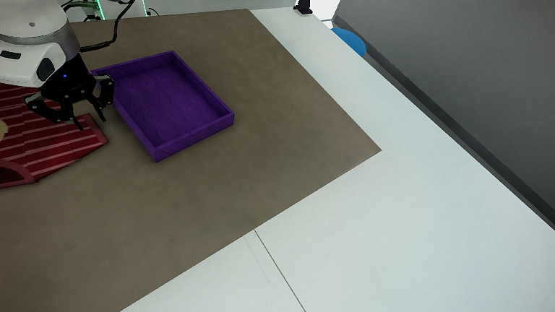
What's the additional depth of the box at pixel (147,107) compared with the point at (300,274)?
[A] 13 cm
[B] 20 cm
[A]
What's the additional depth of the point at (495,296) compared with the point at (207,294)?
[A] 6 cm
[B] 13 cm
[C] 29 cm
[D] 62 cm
[B]
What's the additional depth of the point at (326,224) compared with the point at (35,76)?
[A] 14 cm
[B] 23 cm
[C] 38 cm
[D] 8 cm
[B]
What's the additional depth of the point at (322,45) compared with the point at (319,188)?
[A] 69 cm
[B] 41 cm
[B]
